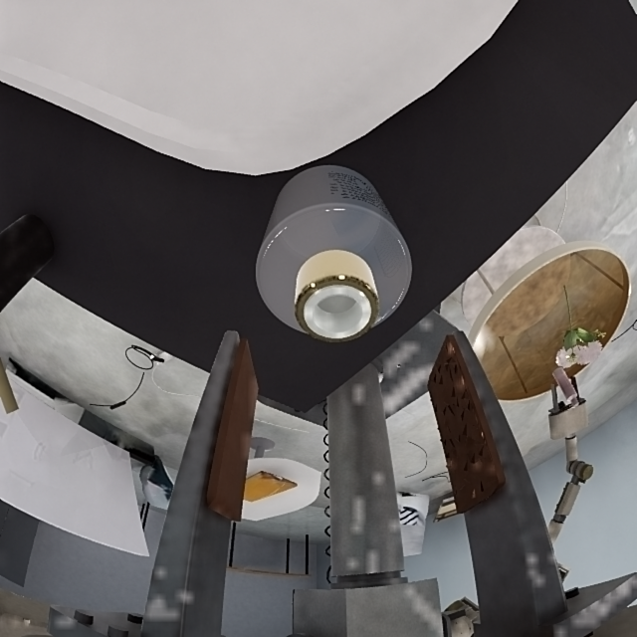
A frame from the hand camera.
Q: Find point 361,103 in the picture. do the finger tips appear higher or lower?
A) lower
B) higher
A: A
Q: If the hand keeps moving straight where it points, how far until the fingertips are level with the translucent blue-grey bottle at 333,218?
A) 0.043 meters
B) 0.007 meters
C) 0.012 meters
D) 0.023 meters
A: A
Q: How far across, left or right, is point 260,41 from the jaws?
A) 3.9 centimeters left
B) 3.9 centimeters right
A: A
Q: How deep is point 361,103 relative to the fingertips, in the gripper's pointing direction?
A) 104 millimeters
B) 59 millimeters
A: A
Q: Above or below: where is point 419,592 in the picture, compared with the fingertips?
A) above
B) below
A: B
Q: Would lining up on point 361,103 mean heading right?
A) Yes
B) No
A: A
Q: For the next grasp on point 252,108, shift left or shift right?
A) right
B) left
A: B
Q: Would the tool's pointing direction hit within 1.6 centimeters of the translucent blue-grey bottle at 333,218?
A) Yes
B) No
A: B
